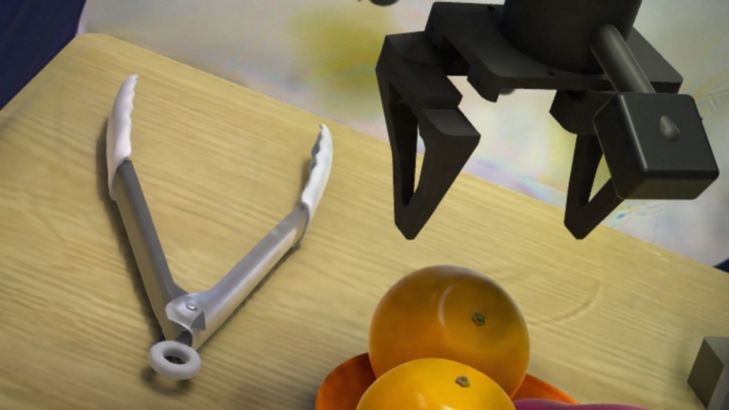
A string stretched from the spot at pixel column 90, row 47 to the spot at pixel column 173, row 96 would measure 0.06 metres.
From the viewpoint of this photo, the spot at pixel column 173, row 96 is 1.55 metres away.
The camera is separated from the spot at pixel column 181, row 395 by 1.29 metres.
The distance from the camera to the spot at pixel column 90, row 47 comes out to 1.57 metres.
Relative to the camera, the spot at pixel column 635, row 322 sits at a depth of 1.47 metres.
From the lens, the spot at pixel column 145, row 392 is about 1.29 metres away.
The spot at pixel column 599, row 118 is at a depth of 1.19 metres.
